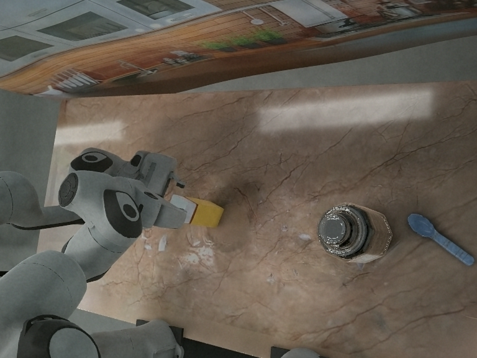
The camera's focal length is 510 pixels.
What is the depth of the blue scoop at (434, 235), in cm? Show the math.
Actual size ~ 14.7 cm
Edge pixels: (408, 216), (472, 263)
Apparent size = sqrt((472 - 408)**2 + (263 - 216)**2) = 79 px
Distance from the camera = focal length * actual size / apparent size = 510 * 14.7 / 79 = 94.9 cm
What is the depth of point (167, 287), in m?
1.388
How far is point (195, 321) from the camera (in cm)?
131.3
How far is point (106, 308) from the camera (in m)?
1.513
